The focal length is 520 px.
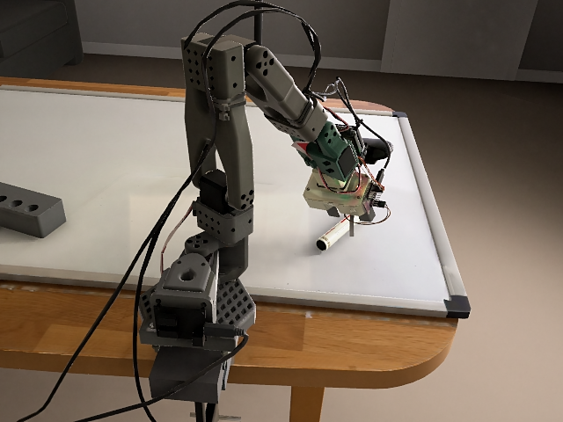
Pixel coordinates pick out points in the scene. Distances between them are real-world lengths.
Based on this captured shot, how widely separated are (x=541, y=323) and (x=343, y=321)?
1316 millimetres

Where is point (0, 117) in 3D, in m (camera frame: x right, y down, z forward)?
(-0.530, -0.177, 0.976)

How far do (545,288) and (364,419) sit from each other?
34.27 inches

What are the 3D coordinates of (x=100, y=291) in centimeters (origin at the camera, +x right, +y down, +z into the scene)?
(-20.9, 9.3, 59.9)

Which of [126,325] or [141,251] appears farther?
[126,325]

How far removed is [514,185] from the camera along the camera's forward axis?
2.365 m

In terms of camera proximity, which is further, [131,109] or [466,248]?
[466,248]

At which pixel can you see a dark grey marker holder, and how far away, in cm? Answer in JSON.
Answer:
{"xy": [40, 215], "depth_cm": 65.3}

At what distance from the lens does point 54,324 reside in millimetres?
553

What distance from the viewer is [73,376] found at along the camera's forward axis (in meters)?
1.389

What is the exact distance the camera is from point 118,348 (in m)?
0.529

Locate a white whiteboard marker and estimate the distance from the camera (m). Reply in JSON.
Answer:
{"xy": [333, 233], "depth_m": 0.676}

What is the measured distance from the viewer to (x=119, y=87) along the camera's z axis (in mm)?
1151

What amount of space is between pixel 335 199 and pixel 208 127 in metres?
0.228

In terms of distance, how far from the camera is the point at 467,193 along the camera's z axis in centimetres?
228.8

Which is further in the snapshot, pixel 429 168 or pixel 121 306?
pixel 429 168

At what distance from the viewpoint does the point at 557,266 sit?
1.875 m

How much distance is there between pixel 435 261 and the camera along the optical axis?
0.661 m

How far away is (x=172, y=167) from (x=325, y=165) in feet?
1.203
